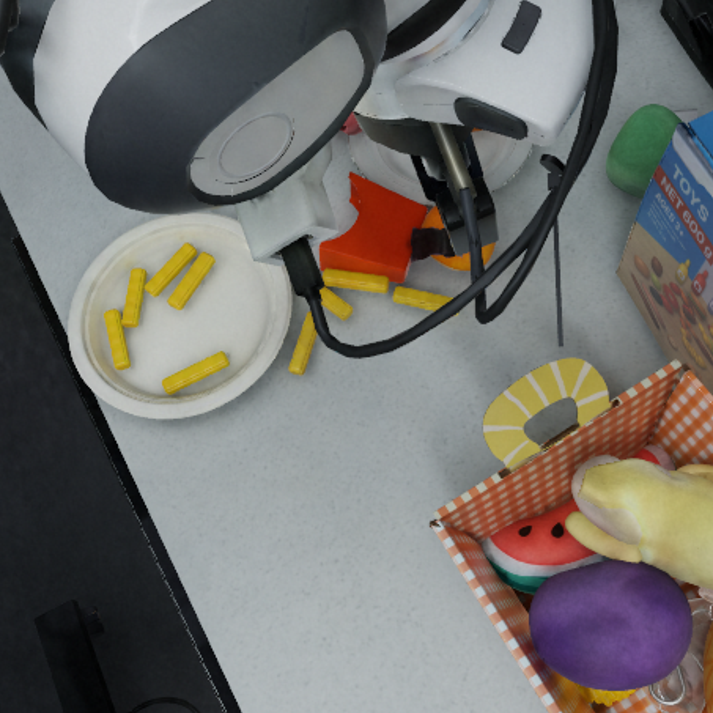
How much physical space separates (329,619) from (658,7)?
58.7 cm

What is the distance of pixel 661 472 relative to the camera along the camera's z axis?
44.5 cm

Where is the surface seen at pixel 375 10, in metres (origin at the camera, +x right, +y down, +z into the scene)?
(0.006, -0.109, 0.253)

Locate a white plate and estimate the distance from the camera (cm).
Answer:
[225, 299], 63.8 cm

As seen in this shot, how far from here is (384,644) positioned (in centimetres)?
52.4

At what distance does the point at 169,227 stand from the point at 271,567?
0.287 metres

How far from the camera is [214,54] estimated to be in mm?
226

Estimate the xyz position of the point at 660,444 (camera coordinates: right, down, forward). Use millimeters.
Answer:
(200, 58, 519)

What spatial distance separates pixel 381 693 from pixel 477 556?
120mm

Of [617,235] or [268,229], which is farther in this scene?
[617,235]

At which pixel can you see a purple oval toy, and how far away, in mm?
[635,616], 415 mm

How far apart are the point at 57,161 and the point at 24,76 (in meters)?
0.508

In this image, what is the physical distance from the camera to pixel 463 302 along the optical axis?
1.018 feet

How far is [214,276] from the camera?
648mm

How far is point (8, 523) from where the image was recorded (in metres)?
1.513

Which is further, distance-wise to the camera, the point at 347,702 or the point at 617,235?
the point at 617,235

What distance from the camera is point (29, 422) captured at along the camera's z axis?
1.591 metres

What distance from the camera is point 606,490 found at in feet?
1.435

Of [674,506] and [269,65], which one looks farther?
[674,506]
